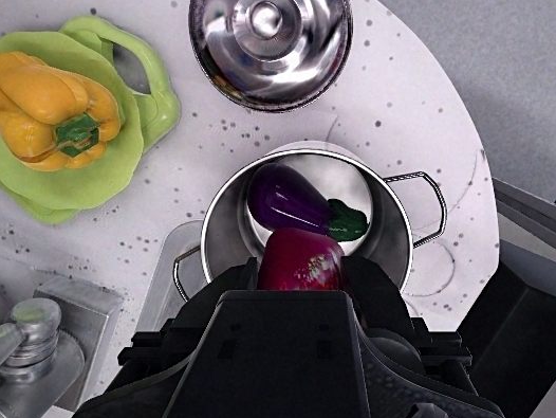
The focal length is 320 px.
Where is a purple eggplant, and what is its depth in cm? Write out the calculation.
Location: (298, 198)
Opposite edges: (250, 180), (347, 241)
Span in the image = sqrt((347 - 250)^2 + (241 - 180)^2) = 115 px
Physical span ≈ 6.9 cm
Depth = focal length * physical span / span in the image = 320 * 6.9 / 115 = 19.2 cm
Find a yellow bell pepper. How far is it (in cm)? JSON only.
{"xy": [24, 89], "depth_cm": 13.4}
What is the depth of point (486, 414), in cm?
7.4
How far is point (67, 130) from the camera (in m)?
0.15
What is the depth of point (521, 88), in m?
0.70
